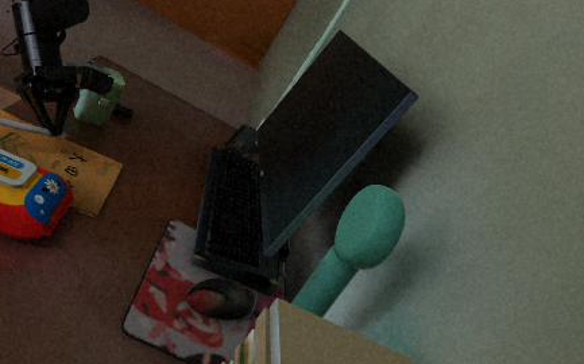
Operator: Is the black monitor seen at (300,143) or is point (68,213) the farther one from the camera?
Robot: black monitor seen at (300,143)
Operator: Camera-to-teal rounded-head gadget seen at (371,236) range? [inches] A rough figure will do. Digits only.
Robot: 20
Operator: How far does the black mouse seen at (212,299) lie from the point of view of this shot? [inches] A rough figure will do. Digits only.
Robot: 26
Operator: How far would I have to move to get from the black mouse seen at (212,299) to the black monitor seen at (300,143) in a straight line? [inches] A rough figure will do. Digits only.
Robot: 13
